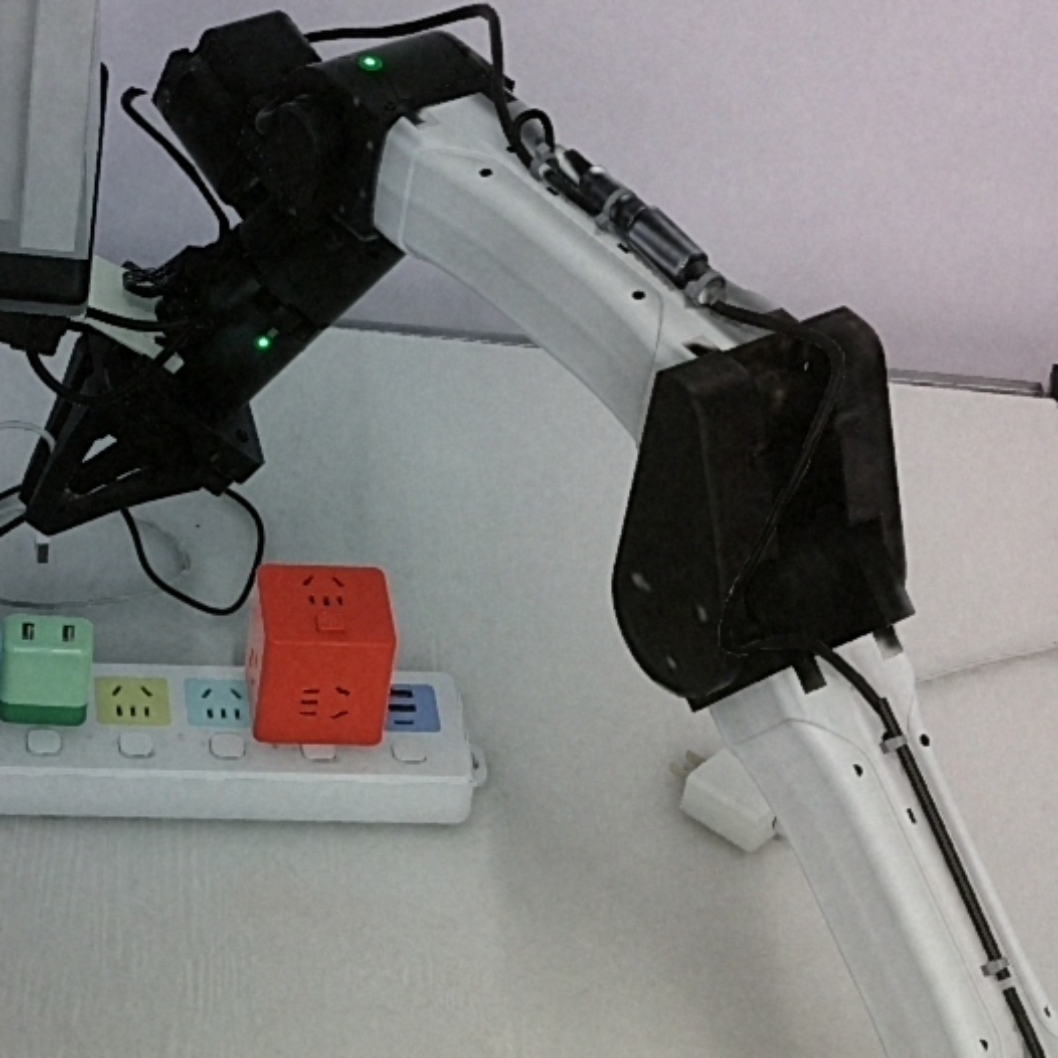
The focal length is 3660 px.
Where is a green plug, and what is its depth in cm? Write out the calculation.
Position in the image: (31, 690)
Opposite edges: (42, 723), (48, 615)
Size in pixels = sqrt((48 - 42)**2 + (723 - 615)**2) = 108 px
True size ~ 5.0 cm
Distance = focal length * true size / size in pixels = 3660 * 5.0 / 108 = 169.4 cm
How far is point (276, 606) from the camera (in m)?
1.651
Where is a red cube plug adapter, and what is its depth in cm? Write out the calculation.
Position in the image: (292, 636)
Opposite edges: (317, 743), (322, 565)
Size in pixels = sqrt((322 - 317)**2 + (743 - 565)**2) = 178 px
True size ~ 8.2 cm
Distance = focal length * true size / size in pixels = 3660 * 8.2 / 178 = 168.6 cm
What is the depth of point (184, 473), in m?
1.543
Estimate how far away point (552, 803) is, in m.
1.697
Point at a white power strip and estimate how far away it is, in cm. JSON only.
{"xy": [165, 737], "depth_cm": 166.2}
